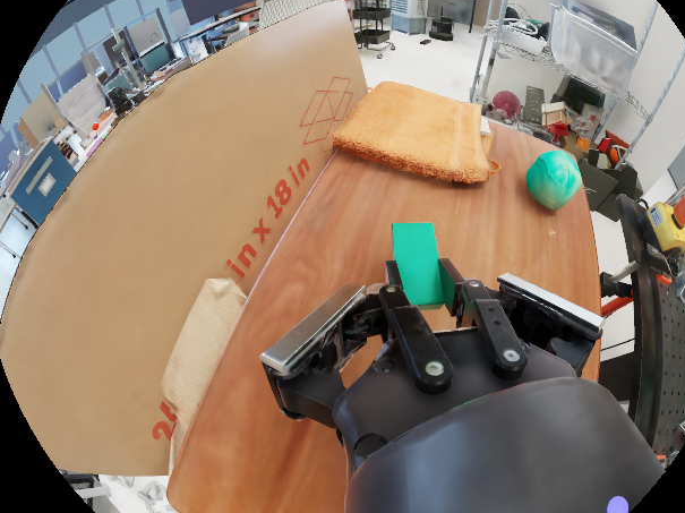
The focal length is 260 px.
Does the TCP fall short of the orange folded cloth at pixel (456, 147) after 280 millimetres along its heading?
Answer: No
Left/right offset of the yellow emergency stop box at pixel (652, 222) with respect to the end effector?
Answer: 419 millimetres right
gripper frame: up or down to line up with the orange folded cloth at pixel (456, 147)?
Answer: Up
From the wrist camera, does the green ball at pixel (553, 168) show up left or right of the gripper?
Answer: Right
